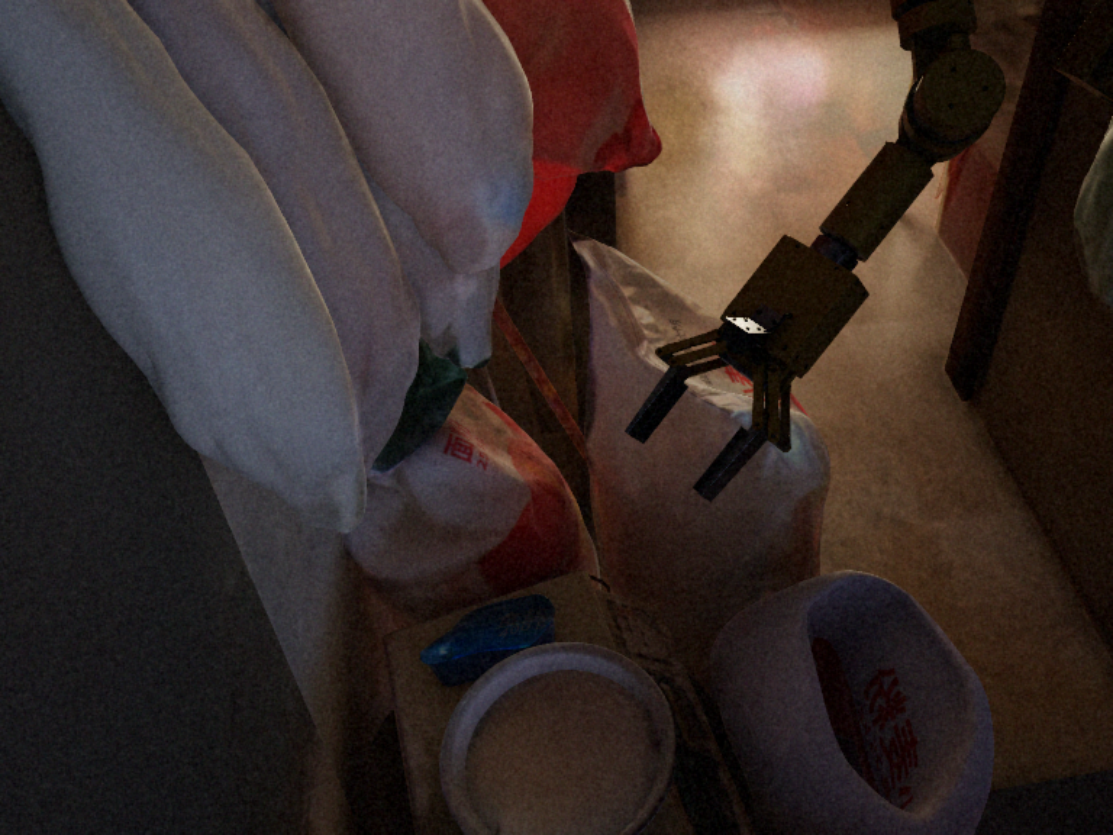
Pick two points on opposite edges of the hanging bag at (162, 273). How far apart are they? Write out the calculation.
Physical span ~ 11.5 cm
Edges: (94, 312), (279, 207)
Span in the image = sqrt((279 - 94)**2 + (312 - 207)**2) = 213 px
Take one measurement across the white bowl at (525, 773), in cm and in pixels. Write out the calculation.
Physical span ~ 20.4 cm
Edges: (443, 738), (677, 738)
Span in the image = 677 - 443 = 234 px
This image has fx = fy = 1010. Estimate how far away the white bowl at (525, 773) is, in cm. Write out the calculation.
Distance from the camera = focal length * physical span / span in the image = 1010 * 20.4 / 234 = 88.1 cm
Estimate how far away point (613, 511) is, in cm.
123.1
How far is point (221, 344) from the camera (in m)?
0.536
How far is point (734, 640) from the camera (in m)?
1.065
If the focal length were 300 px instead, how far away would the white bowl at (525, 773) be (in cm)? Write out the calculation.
Distance from the camera = focal length * physical span / span in the image = 300 * 20.4 / 234 = 26.2 cm
